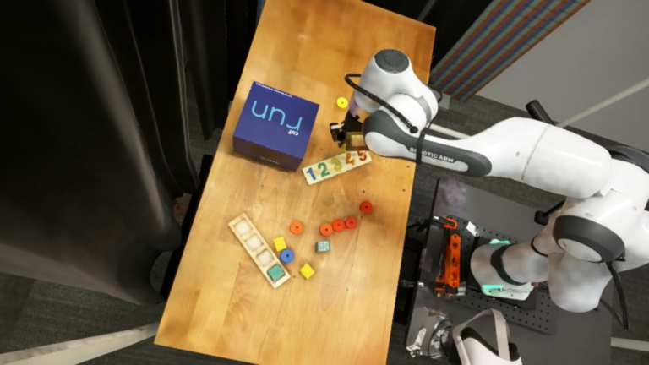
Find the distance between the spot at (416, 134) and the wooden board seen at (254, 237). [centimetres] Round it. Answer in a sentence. The straight-line distance between the spot at (416, 134) and the wooden board seen at (254, 237) is 54 centimetres.
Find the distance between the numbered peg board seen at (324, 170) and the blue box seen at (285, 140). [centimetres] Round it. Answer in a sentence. The straight-line distance between the numbered peg board seen at (324, 170) and the blue box seen at (285, 140) is 18 centimetres.
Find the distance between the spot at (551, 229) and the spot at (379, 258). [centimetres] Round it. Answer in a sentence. The straight-line distance between the spot at (551, 229) and the spot at (379, 258) is 45 centimetres.
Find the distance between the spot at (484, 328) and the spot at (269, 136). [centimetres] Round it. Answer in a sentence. The straight-line distance between the spot at (484, 328) and the spot at (269, 136) is 94 centimetres.
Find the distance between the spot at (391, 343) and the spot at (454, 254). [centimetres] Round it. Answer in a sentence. The straight-line distance between the spot at (391, 343) and the spot at (454, 254) is 88 centimetres.
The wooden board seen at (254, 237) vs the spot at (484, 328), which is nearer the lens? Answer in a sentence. Of the two, the wooden board seen at (254, 237) and the spot at (484, 328), the one nearest the camera is the wooden board seen at (254, 237).
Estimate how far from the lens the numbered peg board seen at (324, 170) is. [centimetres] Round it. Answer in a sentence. The distance from the camera to the numbered peg board seen at (324, 170) comes out to 113 centimetres.
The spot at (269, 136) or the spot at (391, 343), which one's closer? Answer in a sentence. The nearer to the camera, of the spot at (391, 343) and the spot at (269, 136), is the spot at (269, 136).
